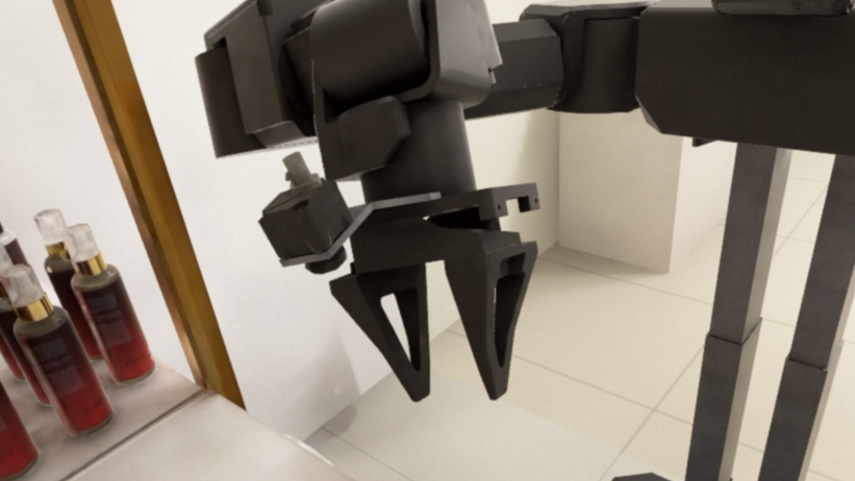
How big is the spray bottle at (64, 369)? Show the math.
Real size: about 18.3 cm
Opposite edges: (10, 266), (97, 430)
Size in pixels = sqrt((97 - 10)^2 + (430 - 266)^2) = 186 px
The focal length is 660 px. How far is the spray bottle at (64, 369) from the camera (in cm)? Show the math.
Depth = focal length * real size / size in pixels = 660 * 18.3 / 186 = 64.9 cm
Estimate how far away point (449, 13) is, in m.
0.299
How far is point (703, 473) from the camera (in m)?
0.966
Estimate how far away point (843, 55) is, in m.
0.516
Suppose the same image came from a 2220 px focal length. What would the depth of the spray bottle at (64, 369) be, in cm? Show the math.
Depth = focal length * real size / size in pixels = 2220 * 18.3 / 186 = 218.4 cm
